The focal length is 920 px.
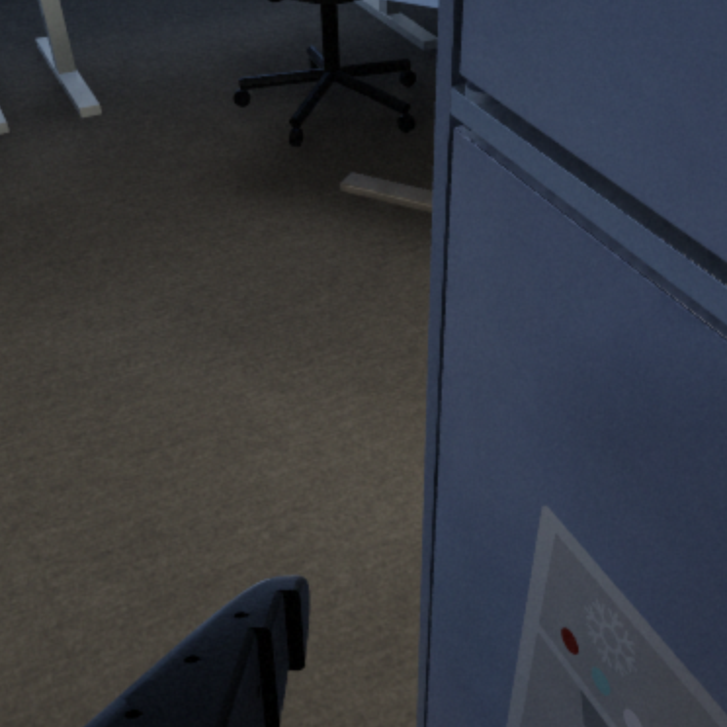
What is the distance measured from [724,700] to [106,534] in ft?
5.326

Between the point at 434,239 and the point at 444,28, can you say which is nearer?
the point at 444,28

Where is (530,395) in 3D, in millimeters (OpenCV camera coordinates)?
(53, 10, 285)

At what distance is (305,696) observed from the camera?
1.455m

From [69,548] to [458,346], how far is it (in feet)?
5.066

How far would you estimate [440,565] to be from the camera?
15.99 inches

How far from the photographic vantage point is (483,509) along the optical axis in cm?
34.4

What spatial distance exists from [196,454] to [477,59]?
169.9cm

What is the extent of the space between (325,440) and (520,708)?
1.556 meters

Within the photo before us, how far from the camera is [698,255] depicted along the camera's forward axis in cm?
20.4

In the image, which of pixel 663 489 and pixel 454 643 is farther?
pixel 454 643

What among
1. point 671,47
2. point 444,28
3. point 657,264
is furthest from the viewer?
point 444,28

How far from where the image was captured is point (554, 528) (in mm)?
296

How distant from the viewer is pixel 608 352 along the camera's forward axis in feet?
0.787

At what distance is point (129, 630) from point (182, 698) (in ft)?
5.202

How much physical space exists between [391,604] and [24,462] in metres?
0.829

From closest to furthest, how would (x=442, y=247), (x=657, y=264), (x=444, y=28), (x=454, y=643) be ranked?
(x=657, y=264) < (x=444, y=28) < (x=442, y=247) < (x=454, y=643)

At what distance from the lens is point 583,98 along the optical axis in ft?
0.730

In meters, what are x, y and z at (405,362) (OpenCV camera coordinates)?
(0.098, -0.001, 2.113)

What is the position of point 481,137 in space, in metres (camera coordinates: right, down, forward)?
(0.035, -0.065, 0.269)

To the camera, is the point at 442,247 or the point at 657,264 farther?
the point at 442,247

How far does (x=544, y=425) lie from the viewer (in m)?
0.283

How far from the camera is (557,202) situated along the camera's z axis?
245 mm
